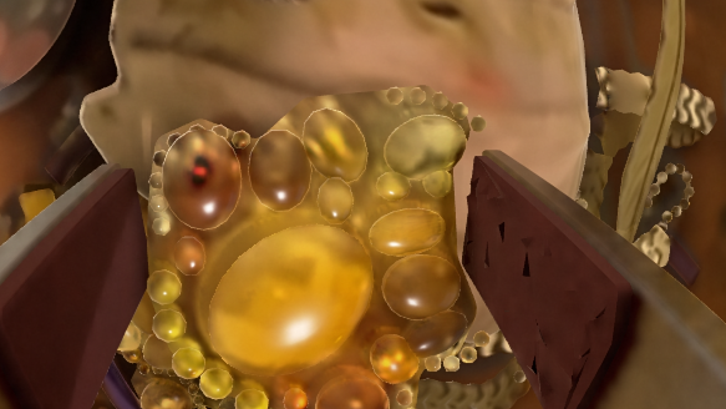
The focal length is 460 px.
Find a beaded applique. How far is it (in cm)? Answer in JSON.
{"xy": [324, 324], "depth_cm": 7.5}
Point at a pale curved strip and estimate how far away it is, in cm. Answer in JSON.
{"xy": [655, 114], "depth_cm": 11.1}
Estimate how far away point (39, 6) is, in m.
0.09
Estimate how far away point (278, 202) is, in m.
0.07
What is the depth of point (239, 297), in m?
0.07
